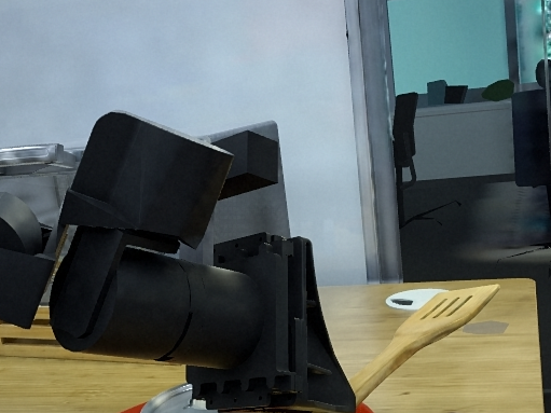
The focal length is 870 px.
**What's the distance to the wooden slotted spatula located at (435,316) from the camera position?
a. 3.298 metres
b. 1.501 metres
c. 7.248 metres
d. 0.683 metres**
d.

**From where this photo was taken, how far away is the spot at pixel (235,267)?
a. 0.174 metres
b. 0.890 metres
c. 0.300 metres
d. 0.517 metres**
d.

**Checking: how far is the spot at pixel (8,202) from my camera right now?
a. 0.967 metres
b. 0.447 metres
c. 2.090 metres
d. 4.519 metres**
b.

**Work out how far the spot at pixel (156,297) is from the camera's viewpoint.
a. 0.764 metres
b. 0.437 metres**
b.

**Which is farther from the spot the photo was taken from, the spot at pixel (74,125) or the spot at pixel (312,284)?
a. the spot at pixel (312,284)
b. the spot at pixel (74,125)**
b.

